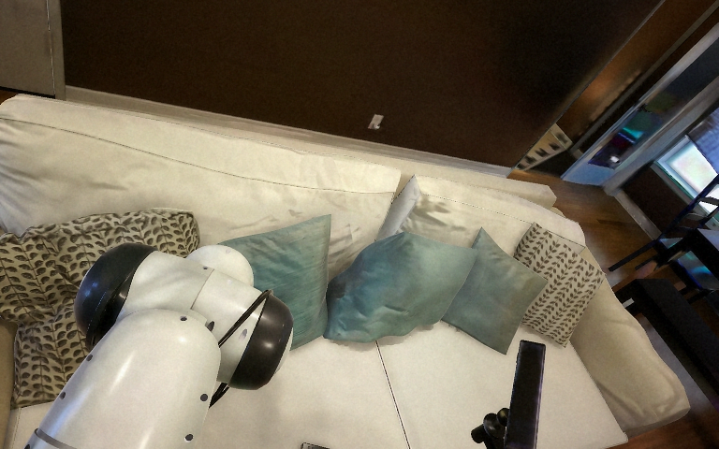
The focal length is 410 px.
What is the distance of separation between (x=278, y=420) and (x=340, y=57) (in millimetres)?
1943

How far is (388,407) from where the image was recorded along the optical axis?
122.8 centimetres

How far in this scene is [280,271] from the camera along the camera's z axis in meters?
1.108

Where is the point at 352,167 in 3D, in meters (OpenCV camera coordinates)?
(-0.022, -0.175, 1.275)

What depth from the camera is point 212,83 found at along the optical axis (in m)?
2.249

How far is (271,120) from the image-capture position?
2.538 meters

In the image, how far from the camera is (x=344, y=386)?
1.196 metres

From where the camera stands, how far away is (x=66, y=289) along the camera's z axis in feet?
2.976

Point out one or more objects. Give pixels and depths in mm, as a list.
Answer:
- teal pillow (390,288): 1240 mm

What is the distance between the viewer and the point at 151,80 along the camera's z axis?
214.2 centimetres

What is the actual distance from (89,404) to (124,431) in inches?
1.21

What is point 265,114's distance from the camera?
2495 millimetres

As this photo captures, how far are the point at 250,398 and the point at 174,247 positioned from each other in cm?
43.2

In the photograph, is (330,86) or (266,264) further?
(330,86)

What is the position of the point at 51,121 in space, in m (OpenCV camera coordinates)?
(-0.665, -0.223, 0.888)

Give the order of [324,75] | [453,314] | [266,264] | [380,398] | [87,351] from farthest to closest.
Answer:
[324,75]
[453,314]
[380,398]
[266,264]
[87,351]

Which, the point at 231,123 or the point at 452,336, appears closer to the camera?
the point at 452,336

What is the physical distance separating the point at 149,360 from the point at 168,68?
7.192 ft
